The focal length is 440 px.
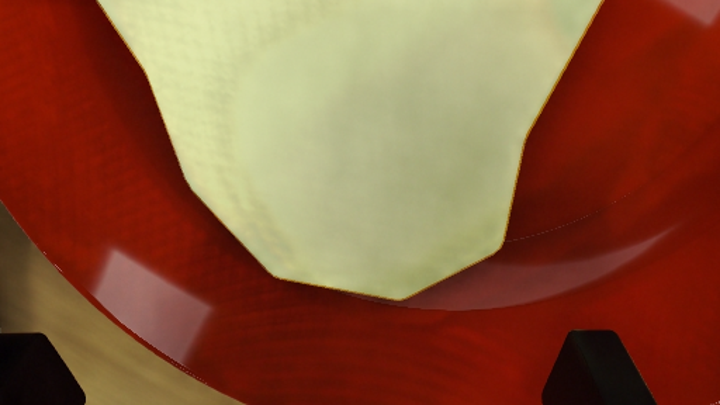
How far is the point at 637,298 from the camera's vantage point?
10.5 centimetres

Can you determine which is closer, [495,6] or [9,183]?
[495,6]

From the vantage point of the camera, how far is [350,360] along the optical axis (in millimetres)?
113

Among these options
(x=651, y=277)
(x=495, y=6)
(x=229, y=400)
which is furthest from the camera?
(x=229, y=400)

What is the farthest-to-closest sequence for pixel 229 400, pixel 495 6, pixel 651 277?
pixel 229 400, pixel 651 277, pixel 495 6

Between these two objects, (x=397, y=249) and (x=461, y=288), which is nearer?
(x=397, y=249)

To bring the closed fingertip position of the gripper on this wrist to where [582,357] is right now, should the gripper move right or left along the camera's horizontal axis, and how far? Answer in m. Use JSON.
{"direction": "right", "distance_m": 0.043}

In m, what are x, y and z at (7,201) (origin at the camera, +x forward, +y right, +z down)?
(0.109, -0.088, 0.000)

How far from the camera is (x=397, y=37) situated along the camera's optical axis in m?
0.084

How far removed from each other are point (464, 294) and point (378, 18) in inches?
2.74

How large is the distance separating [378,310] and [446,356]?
21 millimetres

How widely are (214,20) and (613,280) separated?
107 mm

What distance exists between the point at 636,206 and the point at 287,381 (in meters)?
0.099

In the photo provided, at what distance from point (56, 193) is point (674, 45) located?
0.507 ft

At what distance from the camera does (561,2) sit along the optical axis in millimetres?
82

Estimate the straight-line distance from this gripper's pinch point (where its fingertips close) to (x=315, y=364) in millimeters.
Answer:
33

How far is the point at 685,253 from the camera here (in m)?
0.103

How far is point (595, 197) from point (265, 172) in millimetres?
82

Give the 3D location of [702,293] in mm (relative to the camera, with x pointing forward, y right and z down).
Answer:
(103, 80, 21)

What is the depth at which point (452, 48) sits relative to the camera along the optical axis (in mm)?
84

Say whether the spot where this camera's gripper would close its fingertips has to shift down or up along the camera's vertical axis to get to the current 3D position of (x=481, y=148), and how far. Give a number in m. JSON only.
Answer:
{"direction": "up", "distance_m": 0.032}

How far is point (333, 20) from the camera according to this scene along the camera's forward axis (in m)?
0.083

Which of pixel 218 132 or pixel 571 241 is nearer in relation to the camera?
pixel 218 132

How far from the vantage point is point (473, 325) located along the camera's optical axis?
111 mm

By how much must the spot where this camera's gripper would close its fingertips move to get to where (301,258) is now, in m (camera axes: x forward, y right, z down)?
(0.003, -0.004, -0.009)

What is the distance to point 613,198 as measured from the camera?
110 mm

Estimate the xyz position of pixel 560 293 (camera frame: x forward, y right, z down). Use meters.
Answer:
(0.109, 0.050, 0.023)
